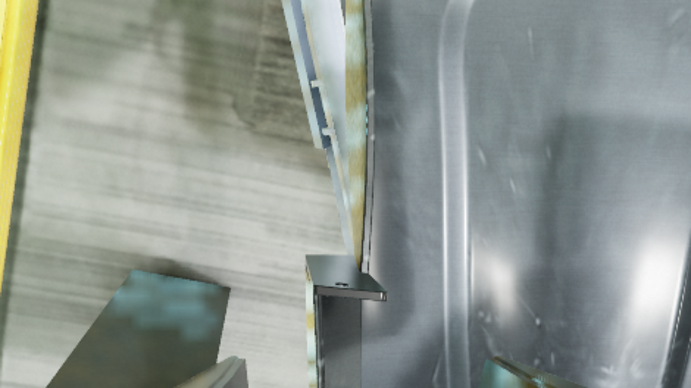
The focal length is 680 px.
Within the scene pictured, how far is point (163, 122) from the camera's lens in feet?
3.029

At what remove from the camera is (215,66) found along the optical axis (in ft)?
3.016

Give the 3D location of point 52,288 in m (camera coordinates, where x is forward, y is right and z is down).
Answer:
(0.941, -0.414, 0.133)

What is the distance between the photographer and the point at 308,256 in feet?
0.542

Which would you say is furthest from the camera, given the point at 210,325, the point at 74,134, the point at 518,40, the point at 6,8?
the point at 74,134

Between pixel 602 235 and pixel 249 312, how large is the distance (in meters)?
0.834

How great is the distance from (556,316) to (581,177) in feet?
0.126

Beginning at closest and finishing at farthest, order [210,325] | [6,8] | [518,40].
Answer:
[518,40] < [6,8] < [210,325]

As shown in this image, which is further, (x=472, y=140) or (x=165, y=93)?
(x=165, y=93)

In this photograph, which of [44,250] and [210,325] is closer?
[210,325]

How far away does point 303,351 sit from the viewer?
0.996 m

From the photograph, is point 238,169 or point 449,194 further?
point 238,169

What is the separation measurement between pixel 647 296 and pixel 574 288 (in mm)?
20

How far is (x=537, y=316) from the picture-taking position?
18.8 centimetres

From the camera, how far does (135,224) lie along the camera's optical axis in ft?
3.084

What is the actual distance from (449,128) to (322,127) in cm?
25.4

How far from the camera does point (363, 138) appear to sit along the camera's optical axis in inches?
5.94

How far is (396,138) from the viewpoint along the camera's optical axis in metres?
0.174

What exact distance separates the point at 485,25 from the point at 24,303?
0.929m

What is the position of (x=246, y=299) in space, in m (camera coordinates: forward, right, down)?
(0.974, -0.143, 0.152)

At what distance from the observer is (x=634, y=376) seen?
0.625 feet

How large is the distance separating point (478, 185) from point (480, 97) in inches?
0.88

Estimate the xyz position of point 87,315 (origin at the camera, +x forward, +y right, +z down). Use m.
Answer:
(0.953, -0.368, 0.173)
